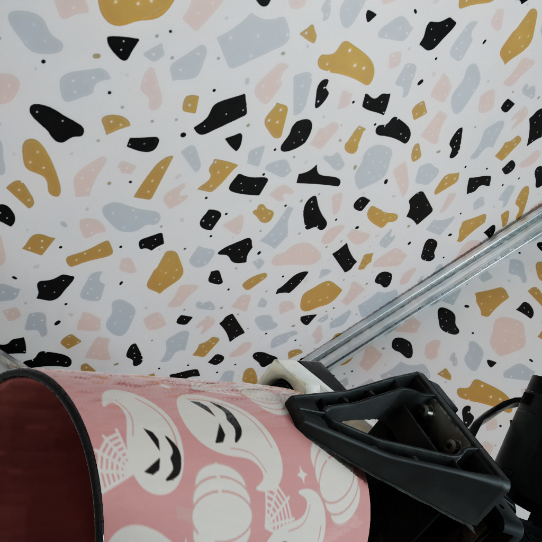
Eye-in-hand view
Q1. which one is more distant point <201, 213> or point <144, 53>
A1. Point <201, 213>.

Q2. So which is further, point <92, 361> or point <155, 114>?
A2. Point <92, 361> is more distant.

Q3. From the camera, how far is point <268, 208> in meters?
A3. Somewhere near 0.732 meters.

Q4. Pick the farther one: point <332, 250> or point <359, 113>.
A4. Point <332, 250> is further.

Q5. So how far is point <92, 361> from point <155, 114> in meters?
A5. About 0.346 meters.

